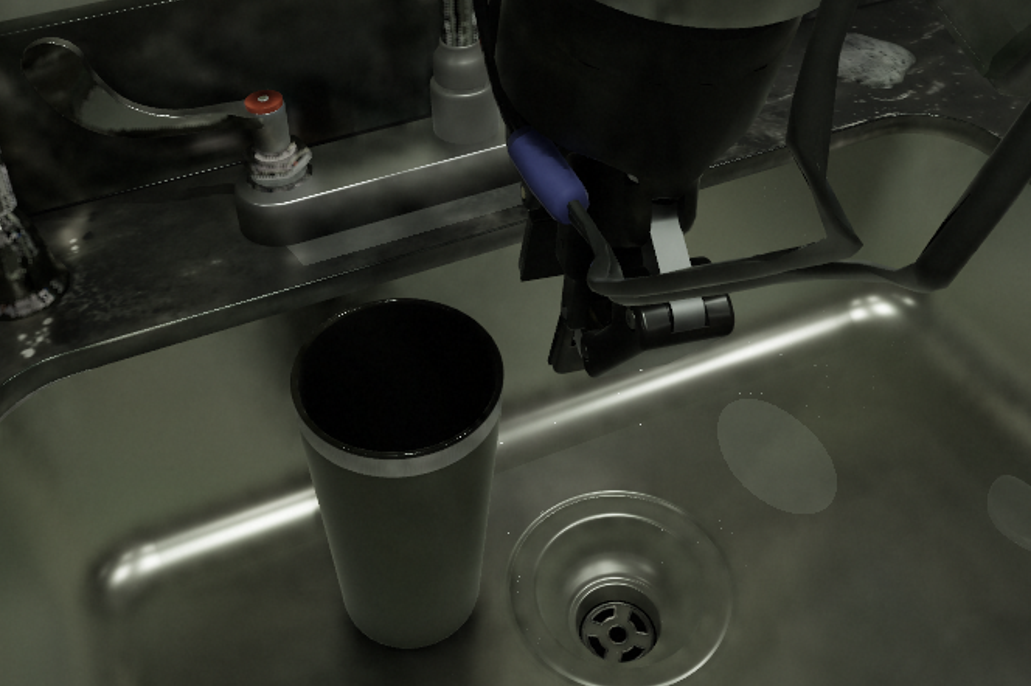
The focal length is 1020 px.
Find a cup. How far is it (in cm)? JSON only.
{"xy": [374, 365], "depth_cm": 46.5}
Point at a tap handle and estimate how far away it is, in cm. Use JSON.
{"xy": [86, 93], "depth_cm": 46.9}
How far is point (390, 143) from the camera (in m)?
0.533
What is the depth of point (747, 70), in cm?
24.0
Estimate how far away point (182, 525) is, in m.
0.538
